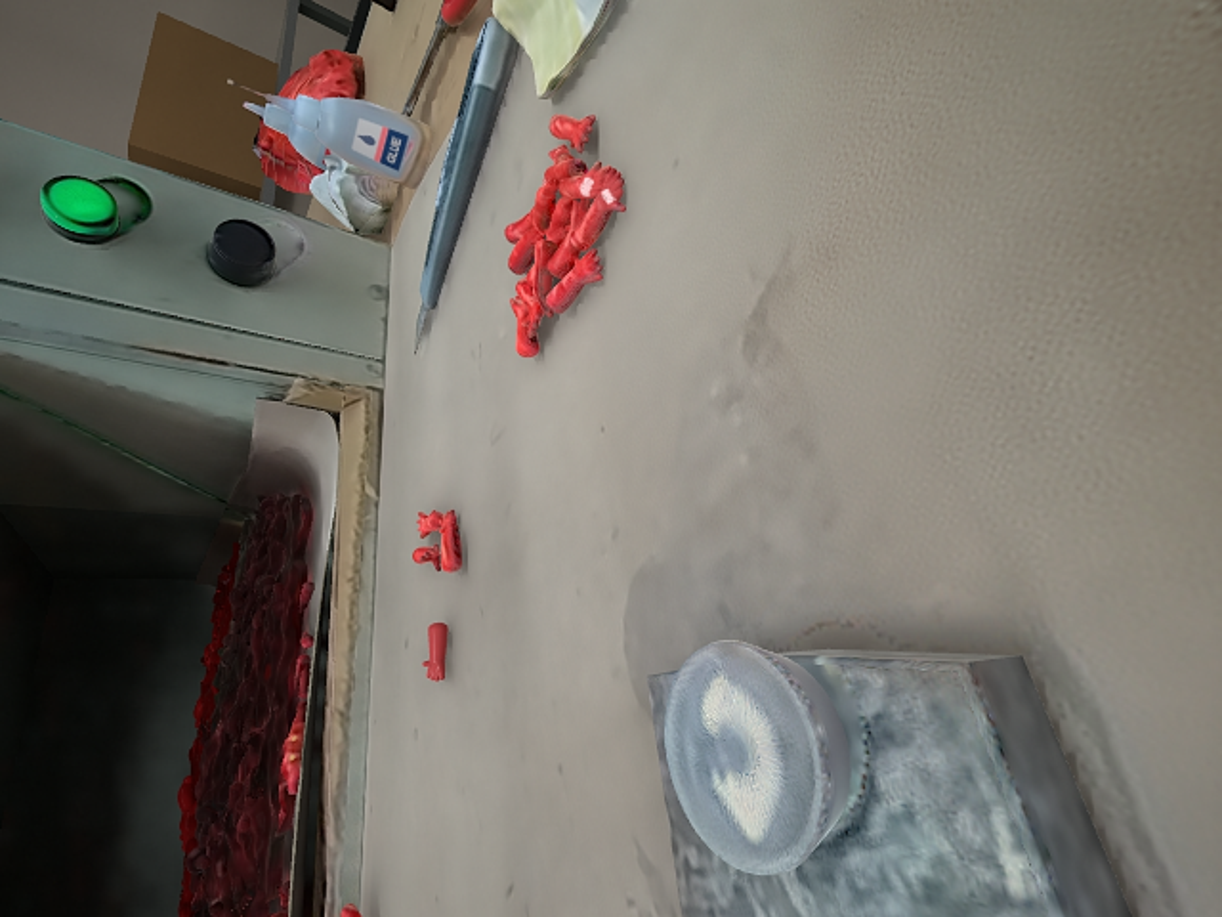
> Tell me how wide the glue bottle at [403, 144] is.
roughly 34 mm
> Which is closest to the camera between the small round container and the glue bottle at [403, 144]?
The small round container is closer to the camera.
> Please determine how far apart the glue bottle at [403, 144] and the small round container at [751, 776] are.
My estimate is 356 mm.
